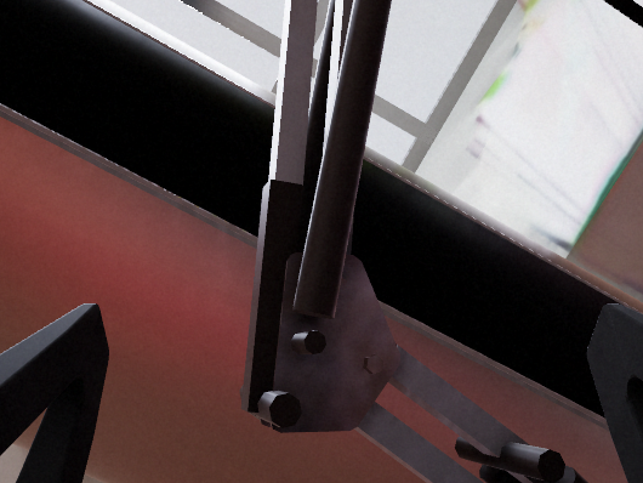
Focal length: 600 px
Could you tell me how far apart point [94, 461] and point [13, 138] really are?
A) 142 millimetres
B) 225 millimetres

B

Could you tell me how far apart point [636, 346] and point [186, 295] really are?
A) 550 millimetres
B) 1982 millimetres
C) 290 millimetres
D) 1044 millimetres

C

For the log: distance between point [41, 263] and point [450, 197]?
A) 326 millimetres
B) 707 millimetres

A

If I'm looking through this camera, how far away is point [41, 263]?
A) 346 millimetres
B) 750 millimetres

A

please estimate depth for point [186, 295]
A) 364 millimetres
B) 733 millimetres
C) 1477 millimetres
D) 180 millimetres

A

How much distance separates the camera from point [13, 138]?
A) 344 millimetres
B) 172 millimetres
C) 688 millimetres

A

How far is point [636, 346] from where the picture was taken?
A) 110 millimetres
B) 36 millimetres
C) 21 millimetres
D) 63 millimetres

A

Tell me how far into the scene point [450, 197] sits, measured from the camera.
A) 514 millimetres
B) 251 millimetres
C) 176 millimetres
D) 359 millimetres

A

